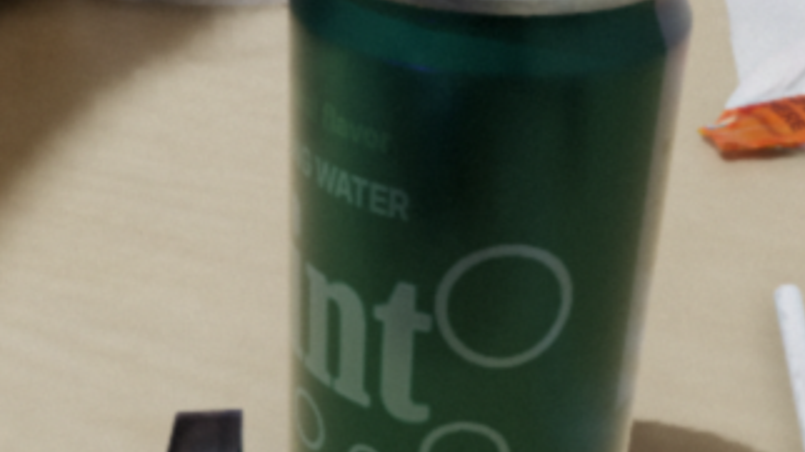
**Question:** What is the projected distance from the fingertips to the white straw @ <793, 318> along the approach direction?
**Answer:** 12.3cm ahead.

**Question:** lateral offset of the green can @ <461, 248> from the end effector's fingertips.
**Answer:** Looks like 1.6cm to the left.

**Question:** Distance the end effector must still advance to draw level with the white plastic spoon @ <756, 91>?
**Answer:** Looks like 25.1cm.

**Question:** How far is it from the fingertips to the point at <341, 188>?
**Answer:** That's about 5.0cm.

**Question:** How far is the green can @ <461, 248> beyond where the jaws currently end, along the gripper axis?
**Answer:** Close to 2.1cm.

